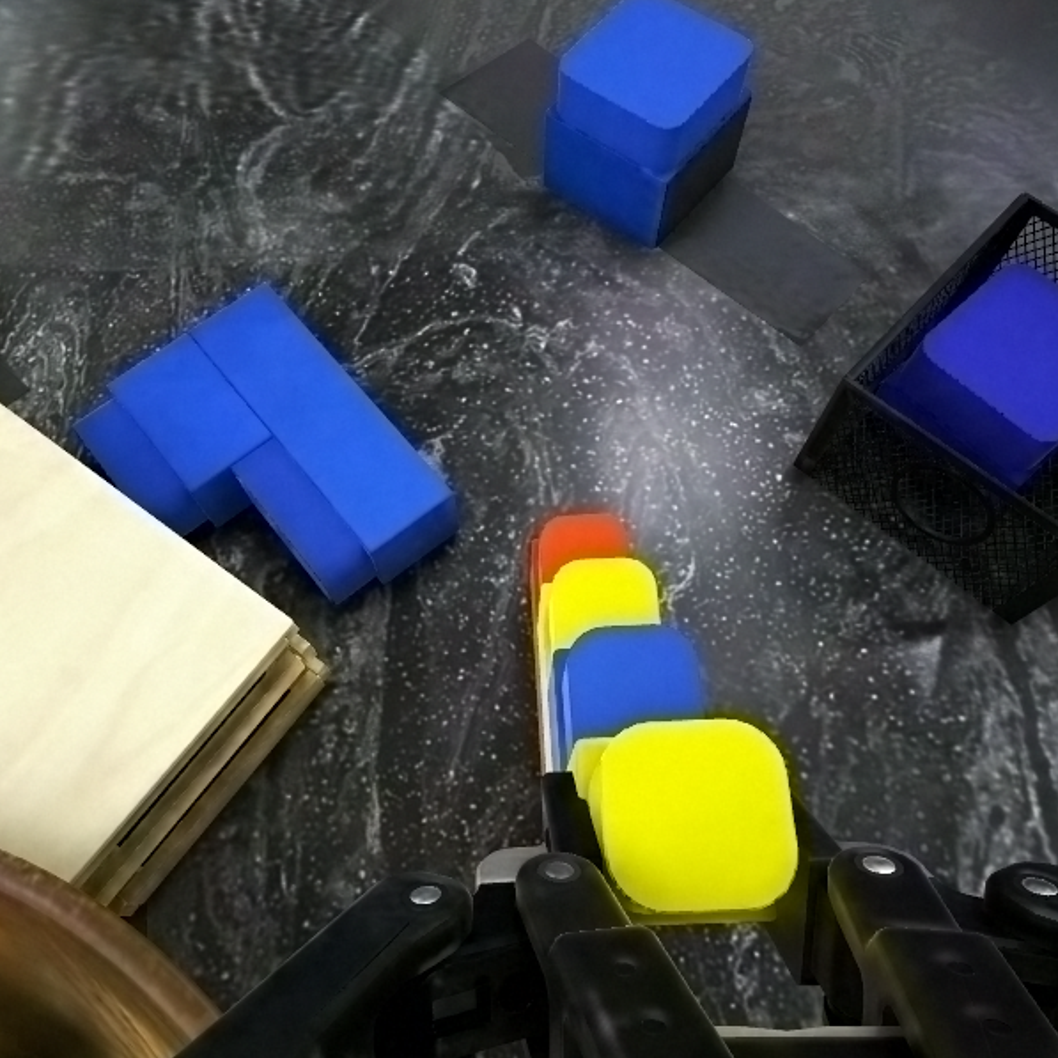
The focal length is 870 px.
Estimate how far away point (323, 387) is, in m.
0.337
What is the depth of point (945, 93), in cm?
41.2
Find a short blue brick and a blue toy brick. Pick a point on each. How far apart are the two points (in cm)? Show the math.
Short blue brick: pixel (151, 429), depth ≈ 33.5 cm
Blue toy brick: pixel (663, 107), depth ≈ 34.0 cm
Offset in the image plane ≈ 23.6 cm
Depth offset = 34.0 − 33.5 = 0.5 cm
Total distance = √(offset in the image plane² + depth offset²) = √(23.6² + 0.5²) = 23.6 cm
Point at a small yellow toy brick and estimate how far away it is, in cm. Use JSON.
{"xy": [706, 860], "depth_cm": 12.6}
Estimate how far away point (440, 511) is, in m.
0.323
